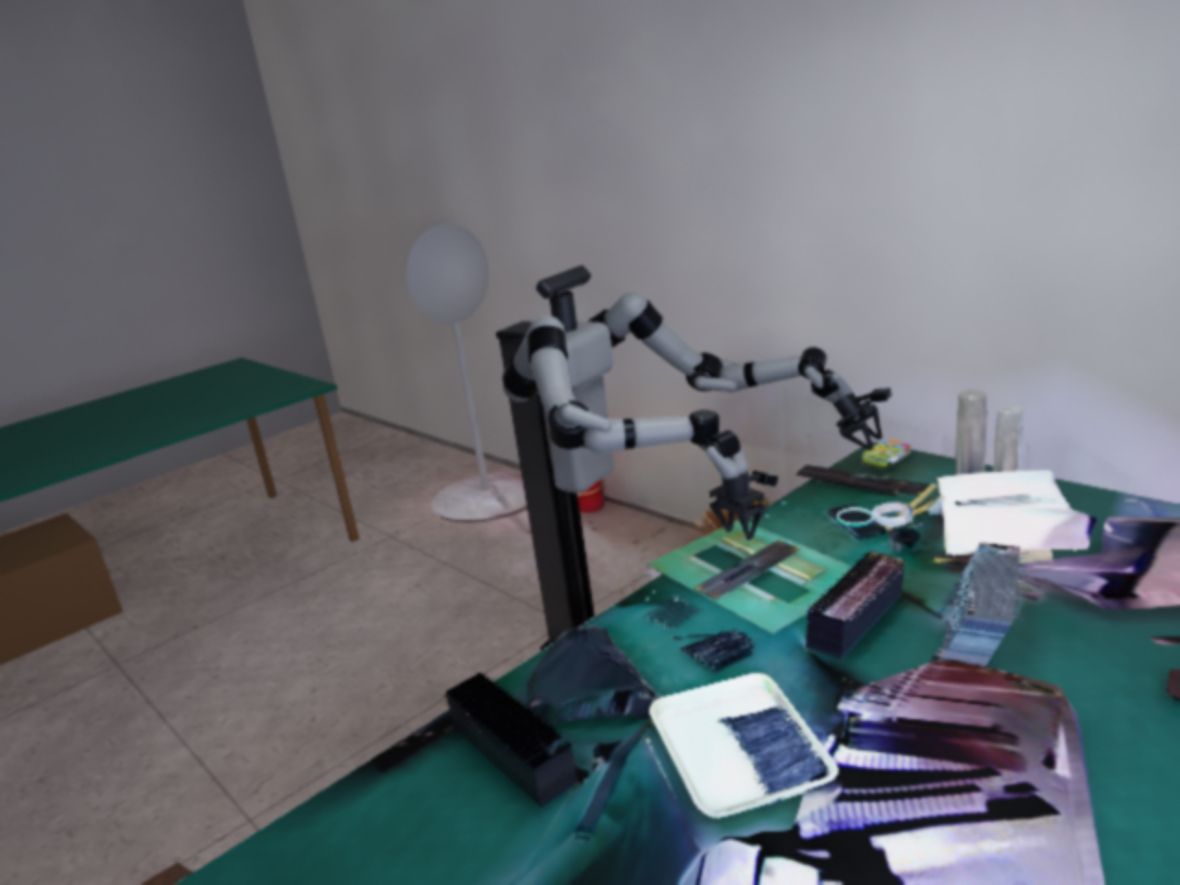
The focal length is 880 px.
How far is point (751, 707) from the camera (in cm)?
152.3
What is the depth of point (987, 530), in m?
1.85
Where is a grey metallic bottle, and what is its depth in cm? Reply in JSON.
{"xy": [976, 421], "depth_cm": 210.1}
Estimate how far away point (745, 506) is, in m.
1.80
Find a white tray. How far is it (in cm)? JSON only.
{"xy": [688, 714], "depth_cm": 152.5}
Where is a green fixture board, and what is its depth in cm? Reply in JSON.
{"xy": [736, 601], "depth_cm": 183.3}
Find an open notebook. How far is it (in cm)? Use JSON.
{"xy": [1026, 530], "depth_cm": 182.0}
